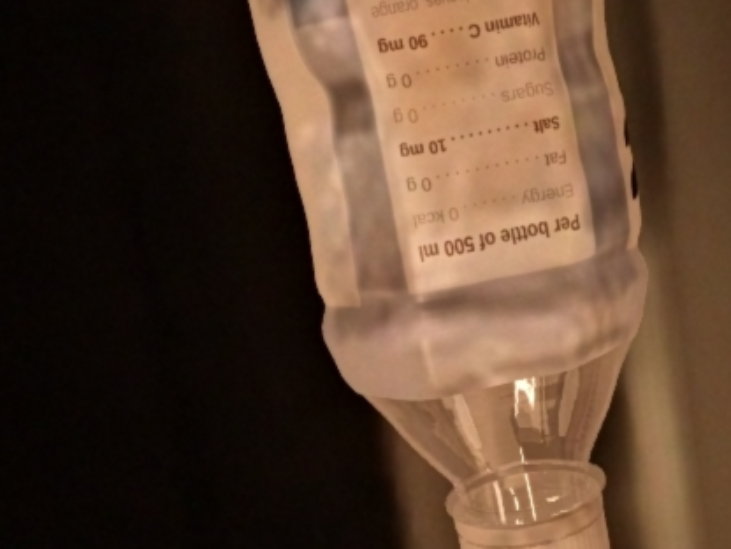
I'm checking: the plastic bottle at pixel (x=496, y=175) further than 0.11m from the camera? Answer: yes
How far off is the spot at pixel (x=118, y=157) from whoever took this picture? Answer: 0.273m
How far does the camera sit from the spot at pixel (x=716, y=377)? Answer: 0.268m
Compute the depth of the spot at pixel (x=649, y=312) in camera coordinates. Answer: 0.267m
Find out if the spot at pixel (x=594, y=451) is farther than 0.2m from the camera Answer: yes
